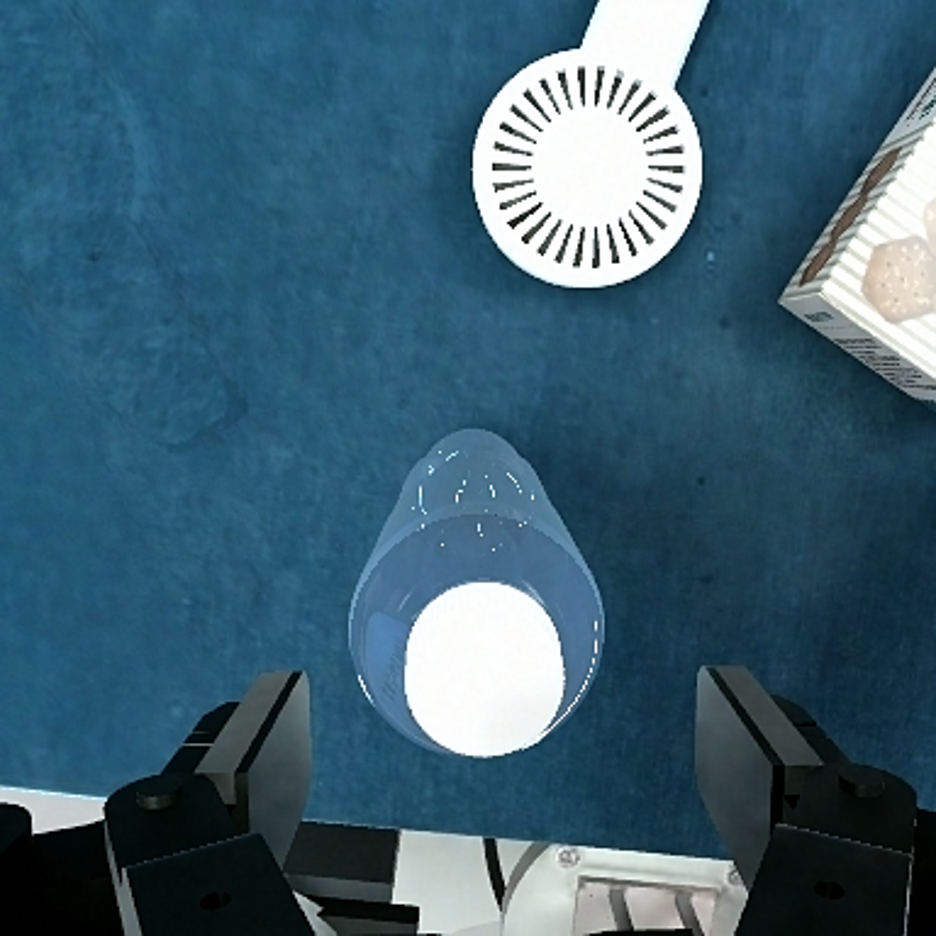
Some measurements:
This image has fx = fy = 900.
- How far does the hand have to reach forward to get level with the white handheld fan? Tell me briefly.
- The white handheld fan: 228 mm.
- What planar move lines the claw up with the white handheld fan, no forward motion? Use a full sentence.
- The move is 38 mm to the right and 142 mm up.
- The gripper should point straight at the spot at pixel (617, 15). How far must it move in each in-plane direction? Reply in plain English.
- Needs 51 mm to the right and 187 mm up to point at the spot at pixel (617, 15).
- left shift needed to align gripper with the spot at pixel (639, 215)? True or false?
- False.
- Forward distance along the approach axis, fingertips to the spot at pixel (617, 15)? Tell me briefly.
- The spot at pixel (617, 15) is 236 mm ahead.
